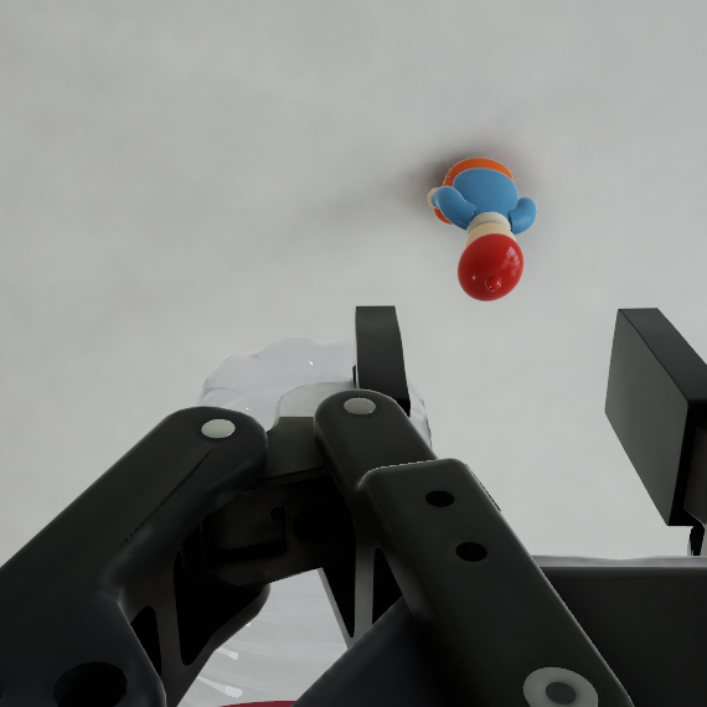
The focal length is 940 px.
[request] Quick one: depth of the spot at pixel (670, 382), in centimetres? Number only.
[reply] 13.9
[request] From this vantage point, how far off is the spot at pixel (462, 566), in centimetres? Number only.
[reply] 8.5
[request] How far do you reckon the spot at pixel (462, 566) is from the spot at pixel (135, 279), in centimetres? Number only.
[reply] 15.4
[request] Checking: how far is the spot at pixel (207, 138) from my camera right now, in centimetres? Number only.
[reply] 19.5
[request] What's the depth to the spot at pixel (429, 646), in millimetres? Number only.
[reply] 83
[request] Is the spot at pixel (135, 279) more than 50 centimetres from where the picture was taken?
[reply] No
